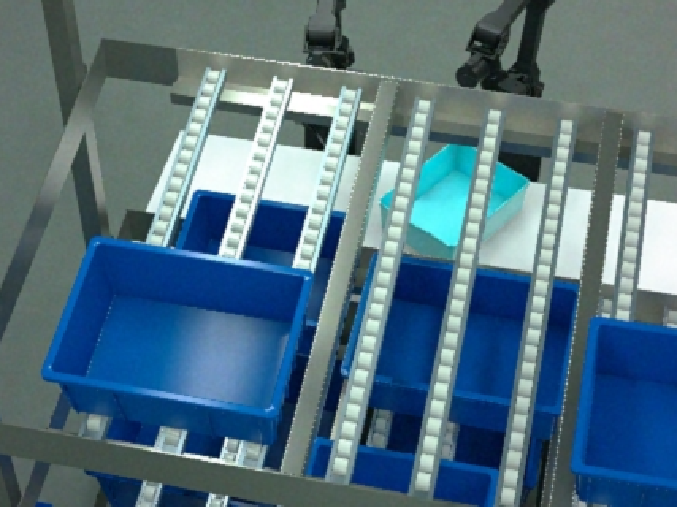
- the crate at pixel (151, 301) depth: 2.60 meters
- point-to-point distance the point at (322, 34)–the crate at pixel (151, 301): 0.89 meters
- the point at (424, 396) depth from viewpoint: 2.92 meters
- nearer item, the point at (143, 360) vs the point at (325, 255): The point at (143, 360)
